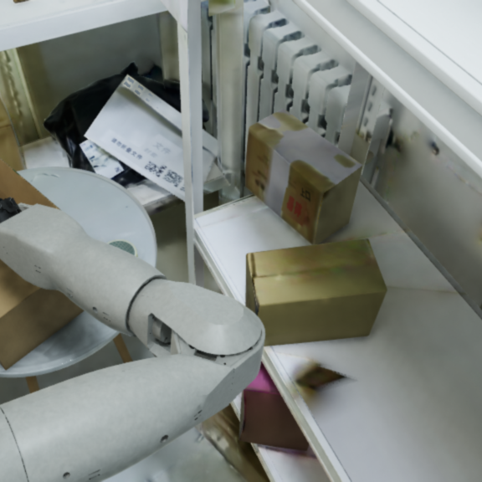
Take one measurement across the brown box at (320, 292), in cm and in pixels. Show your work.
True size ~ 21.7 cm
Opposite edges: (245, 302), (385, 284)
Size in the image = sqrt((385 - 245)**2 + (302 - 284)**2) = 141 px
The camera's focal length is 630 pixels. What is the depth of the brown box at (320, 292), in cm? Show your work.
Depth = focal length * true size / size in the image = 630 * 21.7 / 141 = 97.0 cm
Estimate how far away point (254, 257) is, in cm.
98.7
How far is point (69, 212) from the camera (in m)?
1.569
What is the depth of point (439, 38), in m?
0.456
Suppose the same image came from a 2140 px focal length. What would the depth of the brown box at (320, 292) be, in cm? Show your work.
Depth = focal length * true size / size in the image = 2140 * 21.7 / 141 = 329.3 cm
